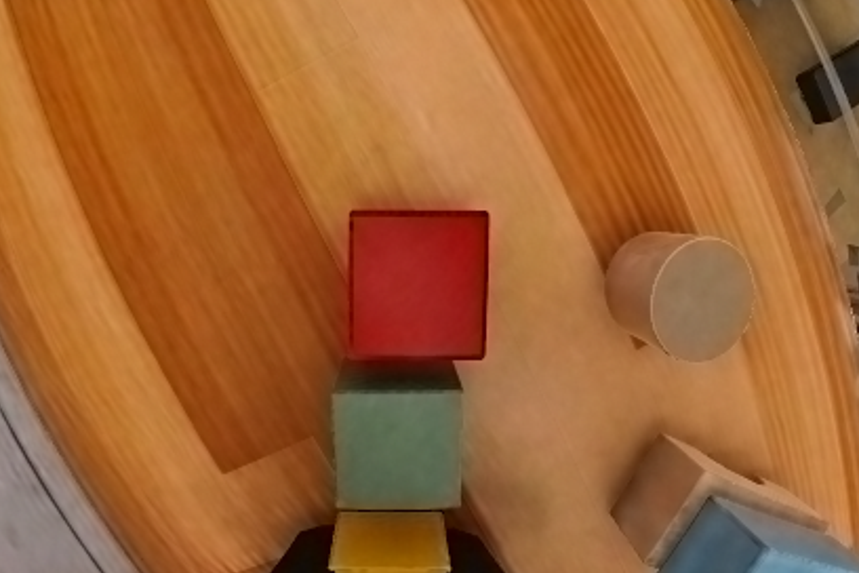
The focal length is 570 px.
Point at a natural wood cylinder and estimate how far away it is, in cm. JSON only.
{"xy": [653, 295], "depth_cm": 11.3}
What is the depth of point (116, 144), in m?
0.14
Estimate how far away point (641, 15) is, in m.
0.14
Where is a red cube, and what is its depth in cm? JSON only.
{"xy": [430, 255], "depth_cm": 11.4}
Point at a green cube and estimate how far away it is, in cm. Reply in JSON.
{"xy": [415, 456], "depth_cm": 11.7}
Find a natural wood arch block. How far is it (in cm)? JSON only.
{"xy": [657, 508], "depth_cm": 12.7}
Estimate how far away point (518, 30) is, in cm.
14.0
